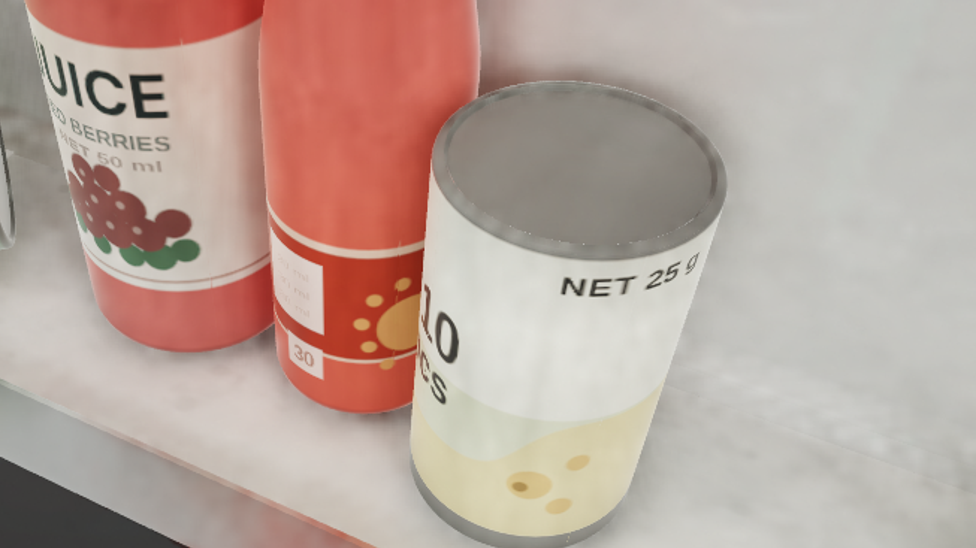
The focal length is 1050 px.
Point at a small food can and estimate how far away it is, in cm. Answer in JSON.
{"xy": [547, 312], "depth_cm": 10.0}
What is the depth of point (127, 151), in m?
0.126
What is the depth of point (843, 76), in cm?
11.5
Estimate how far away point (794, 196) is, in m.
0.127
